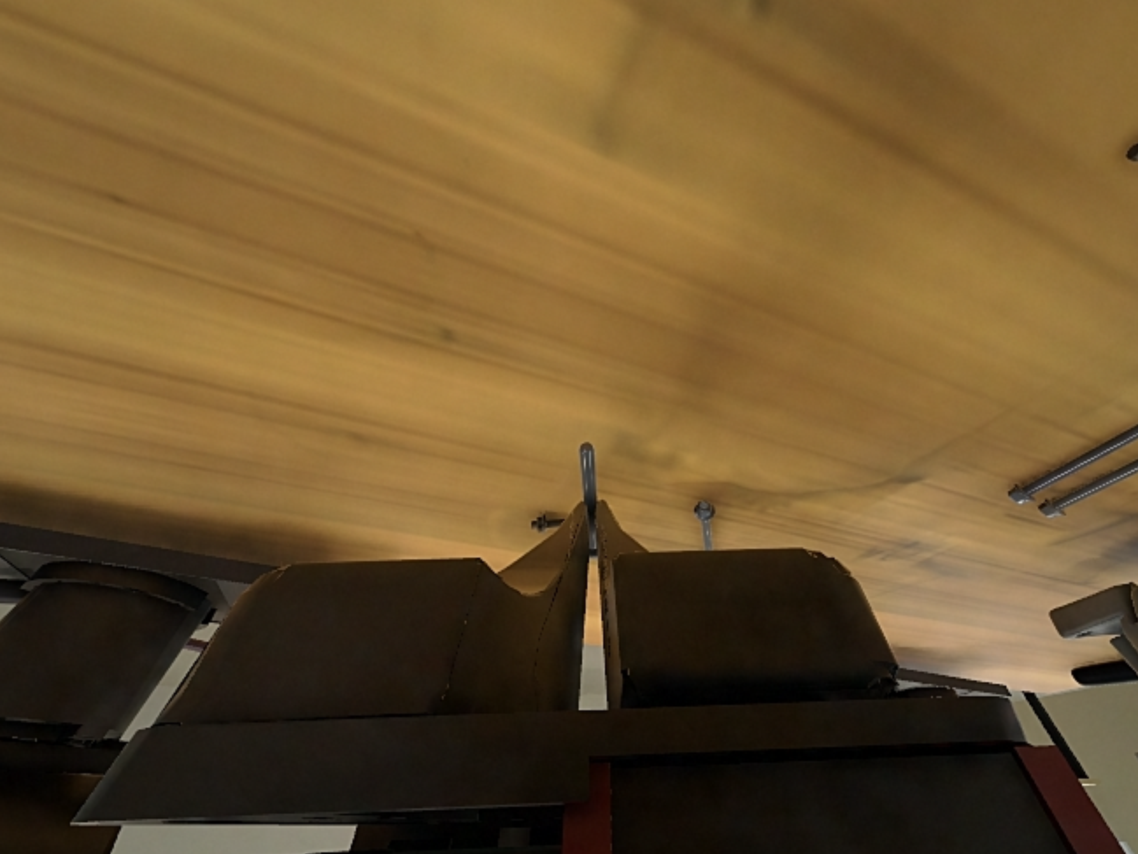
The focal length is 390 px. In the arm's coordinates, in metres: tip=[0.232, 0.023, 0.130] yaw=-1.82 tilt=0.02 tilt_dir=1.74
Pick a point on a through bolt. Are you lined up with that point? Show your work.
Through bolt: pixel (1052, 477)
Spot straight below the gripper: (593, 429)
Offset right in the image ≈ 0.214 m
Offset up in the image ≈ -0.030 m
Image right, in the arm's axes = (cos(yaw), sin(yaw)) = (cos(-1.82), sin(-1.82)) = (-0.247, -0.969)
Image up, in the arm's axes = (-sin(yaw), cos(yaw)) = (0.969, -0.247)
Move = offset right * image right + offset up * image up = 0.214 * (-0.247, -0.969) + (-0.030) * (0.969, -0.247) = (-0.082, -0.200) m
Goal = tip + move = (0.232, 0.023) + (-0.082, -0.200) = (0.150, -0.177) m
Length of the move = sqrt((-0.082)^2 + (-0.200)^2) = 0.216 m
Lined up (within 0.02 m)? 0.216 >= 0.02, so no
